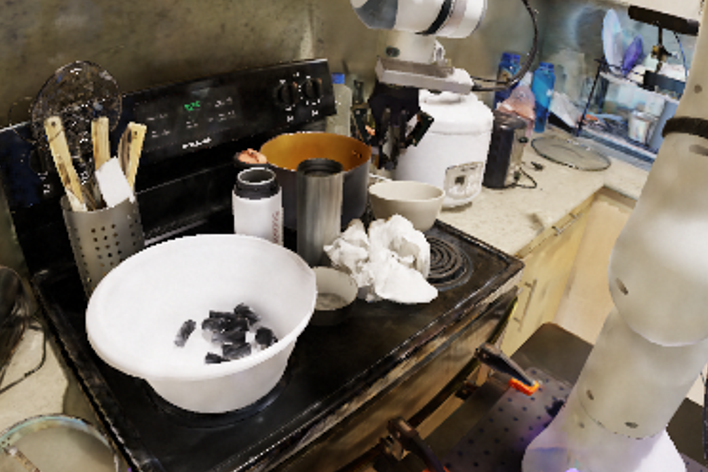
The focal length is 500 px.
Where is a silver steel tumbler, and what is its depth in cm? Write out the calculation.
Location: (326, 206)
Edges: (296, 213), (340, 213)
Size in the image = 340 − 296 = 44 px
Real size ≈ 7.2 cm
Distance from the camera = focal length × real size ÷ size in the image = 500 × 7.2 ÷ 44 = 81.8 cm
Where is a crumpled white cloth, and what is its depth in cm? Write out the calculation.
Location: (366, 257)
Edges: (375, 220), (383, 298)
Size in the image = √((383 − 375)² + (298 − 220)²) = 78 px
Real size ≈ 13.1 cm
Distance from the camera = focal length × real size ÷ size in the image = 500 × 13.1 ÷ 78 = 84.0 cm
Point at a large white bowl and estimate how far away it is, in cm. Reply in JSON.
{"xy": [174, 284], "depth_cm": 67.7}
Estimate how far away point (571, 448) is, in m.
0.454
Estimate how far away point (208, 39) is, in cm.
95.8
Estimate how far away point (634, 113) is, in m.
1.771
